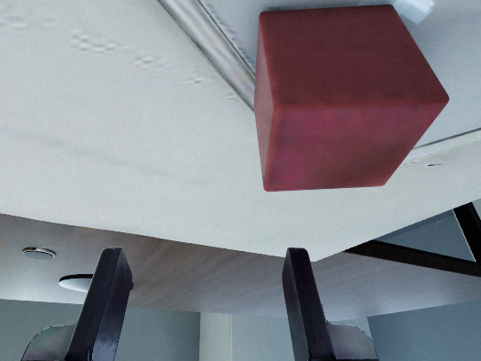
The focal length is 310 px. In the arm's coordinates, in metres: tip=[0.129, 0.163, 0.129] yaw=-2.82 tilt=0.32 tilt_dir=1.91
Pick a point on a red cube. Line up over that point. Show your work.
Red cube: at (381, 96)
Where the gripper would land: (211, 94)
Error right in the image ≈ 0.051 m
Error up in the image ≈ 0.059 m
Image right, in the arm's axes = (cos(yaw), sin(yaw)) = (cos(-2.82), sin(-2.82)) = (-0.949, -0.316)
Image up, in the arm's axes = (-sin(yaw), cos(yaw)) = (0.316, -0.949)
Move = error right × image right + error up × image up = 0.051 × (-0.949, -0.316) + 0.059 × (0.316, -0.949) = (-0.030, -0.072) m
Target = tip + move = (0.129, 0.163) + (-0.030, -0.072) = (0.099, 0.091) m
Distance to move = √((-0.030)² + (-0.072)²) = 0.078 m
Lined up already (within 0.02 m)? 0.078 ≥ 0.02, so no
